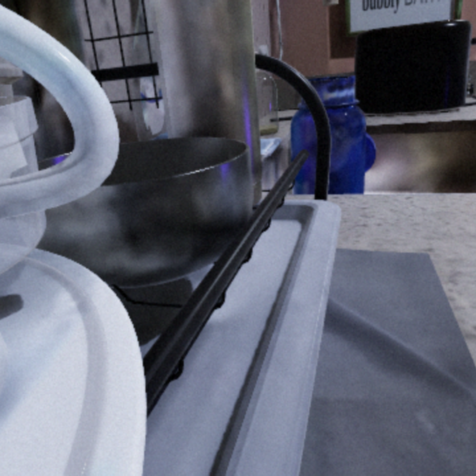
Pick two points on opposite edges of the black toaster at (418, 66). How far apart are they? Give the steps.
True span ≈ 18.7 cm
Edge pixels: (416, 23), (421, 112)
Apparent span = √((421 - 416)² + (112 - 23)²) = 89 px
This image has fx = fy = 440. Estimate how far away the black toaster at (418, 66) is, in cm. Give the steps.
Depth = focal length × true span / apparent span = 440 × 18.7 / 89 = 92.4 cm
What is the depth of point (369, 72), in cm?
100.8
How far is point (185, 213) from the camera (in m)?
0.152
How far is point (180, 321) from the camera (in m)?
0.108
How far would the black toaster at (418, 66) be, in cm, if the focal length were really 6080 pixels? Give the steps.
Depth = focal length × true span / apparent span = 6080 × 18.7 / 89 = 1277.5 cm
